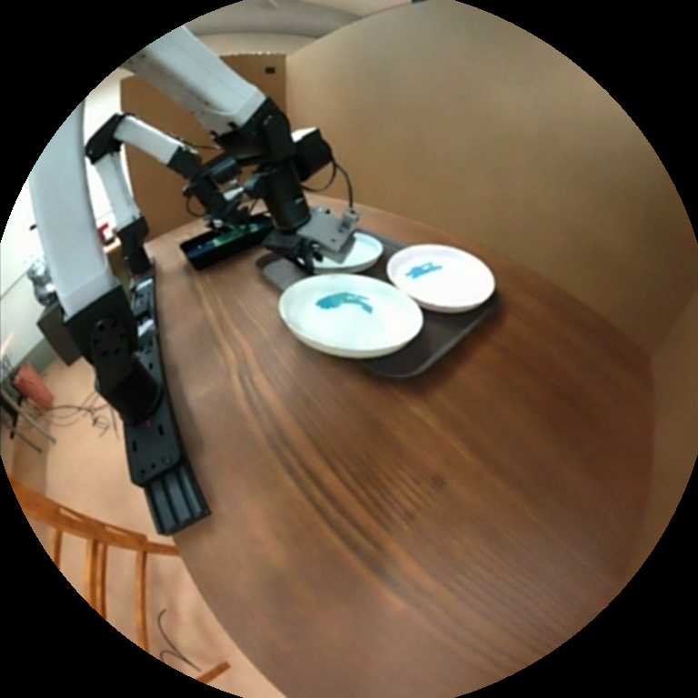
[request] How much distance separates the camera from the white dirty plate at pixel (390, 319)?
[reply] That's 334 mm.
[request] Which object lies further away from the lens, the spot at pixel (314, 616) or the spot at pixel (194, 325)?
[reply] That's the spot at pixel (194, 325).
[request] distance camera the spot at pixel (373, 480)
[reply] 202 mm or so.
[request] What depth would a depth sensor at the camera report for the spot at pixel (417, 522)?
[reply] It's about 172 mm away.
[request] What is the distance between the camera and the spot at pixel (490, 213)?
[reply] That's 499 mm.
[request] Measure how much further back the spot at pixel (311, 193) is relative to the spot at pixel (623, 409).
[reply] Something like 816 mm.
